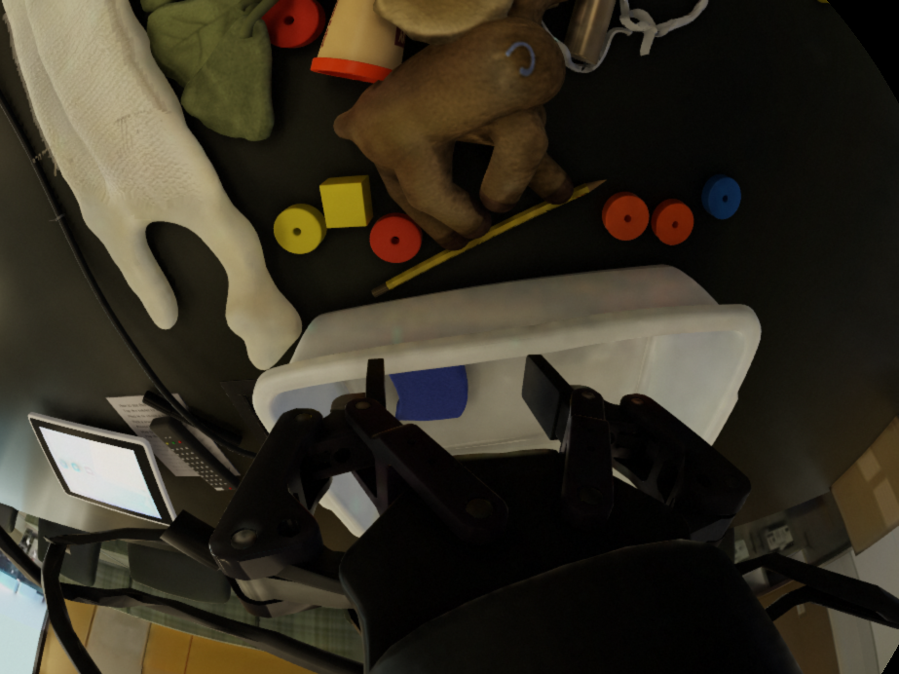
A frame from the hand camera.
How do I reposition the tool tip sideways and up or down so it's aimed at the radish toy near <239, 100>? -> 4.6 inches left / 5.6 inches up
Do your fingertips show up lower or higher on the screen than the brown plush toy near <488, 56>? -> Lower
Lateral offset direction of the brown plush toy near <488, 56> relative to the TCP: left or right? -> Right
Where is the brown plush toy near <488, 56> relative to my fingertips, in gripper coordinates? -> 0.6 inches right / 5.7 inches up / 0.7 inches forward
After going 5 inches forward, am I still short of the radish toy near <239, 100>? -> No
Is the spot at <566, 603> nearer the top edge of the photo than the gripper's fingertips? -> No
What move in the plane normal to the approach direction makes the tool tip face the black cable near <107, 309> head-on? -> 11.5 inches left / 0.1 inches up
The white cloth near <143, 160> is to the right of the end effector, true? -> No
